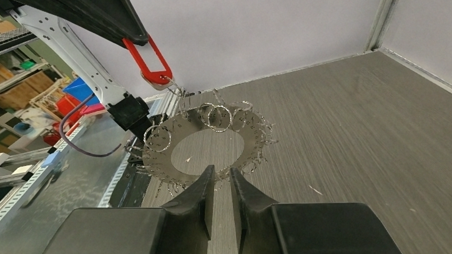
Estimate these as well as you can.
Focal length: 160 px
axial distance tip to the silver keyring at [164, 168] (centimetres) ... 2
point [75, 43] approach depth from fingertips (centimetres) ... 27
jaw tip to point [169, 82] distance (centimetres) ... 8
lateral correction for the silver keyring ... left
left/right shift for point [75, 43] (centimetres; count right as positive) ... -28
